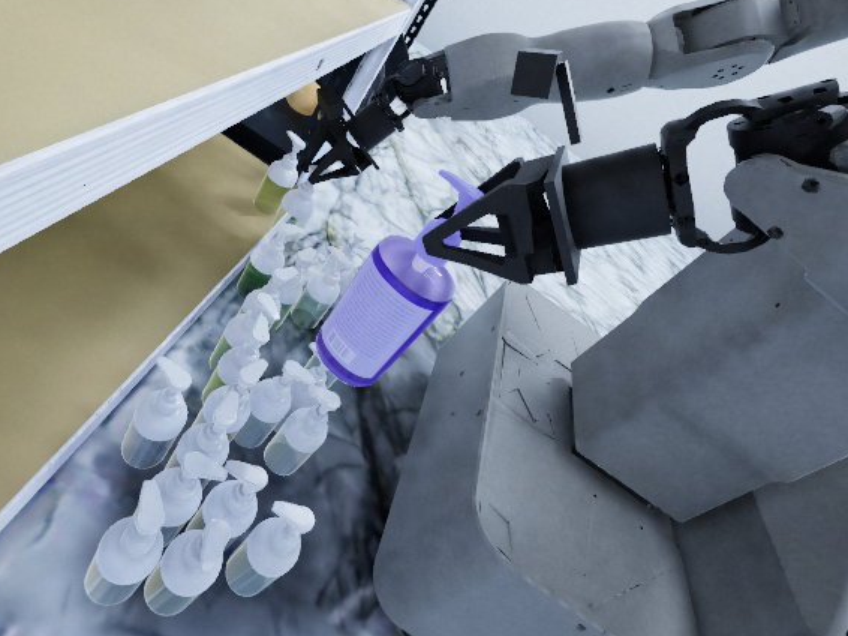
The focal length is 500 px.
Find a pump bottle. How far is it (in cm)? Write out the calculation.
Position in the image: (247, 566)
Endpoints: (244, 541), (280, 577)
Span in the image = sqrt((280 - 244)**2 + (577 - 541)**2) = 51 px
Real span ~ 5.1 cm
Distance from the camera = focal length * real span / span in the image = 500 * 5.1 / 51 = 50.0 cm
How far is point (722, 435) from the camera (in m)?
0.495
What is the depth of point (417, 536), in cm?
52.8
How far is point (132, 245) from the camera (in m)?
0.737
